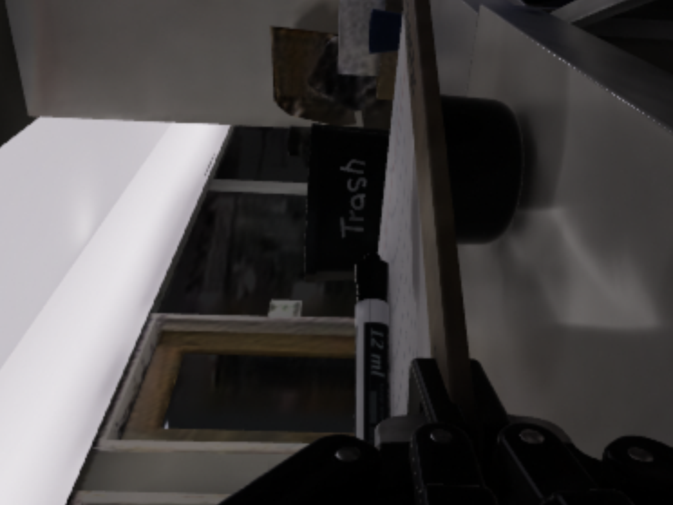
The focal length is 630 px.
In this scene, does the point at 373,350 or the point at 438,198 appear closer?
the point at 438,198

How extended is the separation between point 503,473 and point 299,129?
123.2 cm

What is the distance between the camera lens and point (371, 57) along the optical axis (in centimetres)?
121.1

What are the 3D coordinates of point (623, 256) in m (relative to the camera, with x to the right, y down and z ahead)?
(0.145, 0.002, 0.319)

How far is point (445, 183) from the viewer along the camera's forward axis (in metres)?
0.18

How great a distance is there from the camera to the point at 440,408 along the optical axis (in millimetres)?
137

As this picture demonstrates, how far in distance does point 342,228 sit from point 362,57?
1.911 feet

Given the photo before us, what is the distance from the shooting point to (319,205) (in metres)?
0.75

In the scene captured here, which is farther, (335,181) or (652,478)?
(335,181)

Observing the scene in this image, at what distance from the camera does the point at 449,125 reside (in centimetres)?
46.7

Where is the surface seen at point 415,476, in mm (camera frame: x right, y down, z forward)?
(14, 39, 109)

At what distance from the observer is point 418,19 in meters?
0.22

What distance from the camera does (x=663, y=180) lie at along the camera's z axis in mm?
283

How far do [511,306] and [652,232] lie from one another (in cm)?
21.9

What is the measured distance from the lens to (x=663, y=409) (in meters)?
0.28

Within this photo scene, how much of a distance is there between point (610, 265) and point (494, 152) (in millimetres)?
156

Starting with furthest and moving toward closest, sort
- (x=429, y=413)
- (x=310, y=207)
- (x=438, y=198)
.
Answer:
(x=310, y=207), (x=438, y=198), (x=429, y=413)

